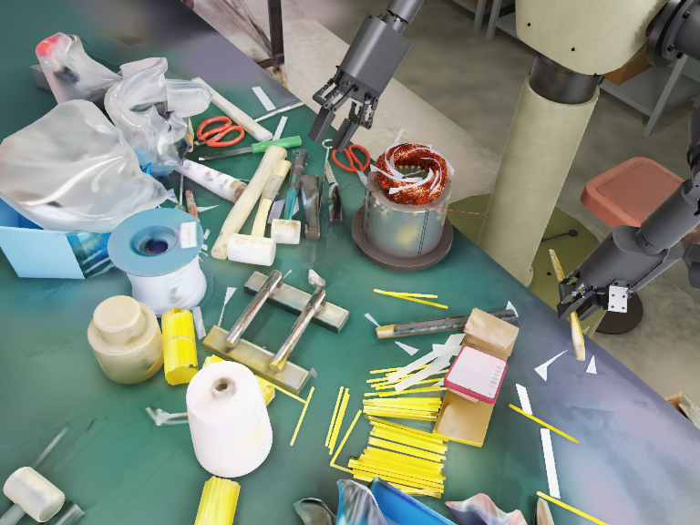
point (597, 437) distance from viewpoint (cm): 99.5
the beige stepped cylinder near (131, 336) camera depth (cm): 96.7
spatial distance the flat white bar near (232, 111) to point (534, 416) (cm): 98.2
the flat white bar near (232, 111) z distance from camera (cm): 149.7
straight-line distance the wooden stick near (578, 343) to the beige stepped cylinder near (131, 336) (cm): 69.0
